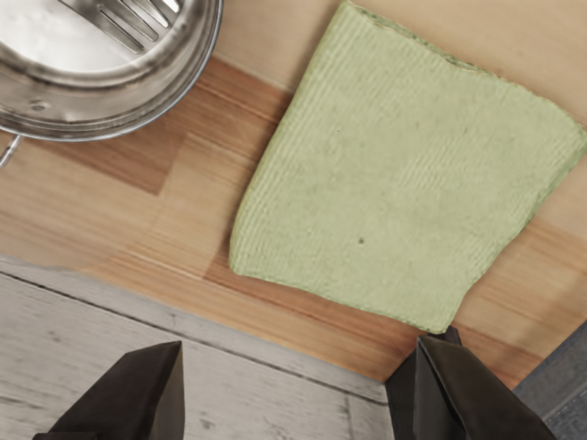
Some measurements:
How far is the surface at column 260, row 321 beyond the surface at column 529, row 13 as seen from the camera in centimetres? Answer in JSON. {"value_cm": 7.2}
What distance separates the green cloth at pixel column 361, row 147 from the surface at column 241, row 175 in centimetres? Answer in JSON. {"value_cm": 4.7}
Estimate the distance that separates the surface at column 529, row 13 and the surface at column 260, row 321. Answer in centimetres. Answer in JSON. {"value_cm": 16.0}
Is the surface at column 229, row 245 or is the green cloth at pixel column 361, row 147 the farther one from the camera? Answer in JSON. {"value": "surface at column 229, row 245"}
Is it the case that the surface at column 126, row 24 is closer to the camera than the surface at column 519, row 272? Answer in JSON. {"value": true}
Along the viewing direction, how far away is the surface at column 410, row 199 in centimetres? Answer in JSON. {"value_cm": 22.2}
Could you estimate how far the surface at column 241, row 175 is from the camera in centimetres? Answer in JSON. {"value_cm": 22.4}
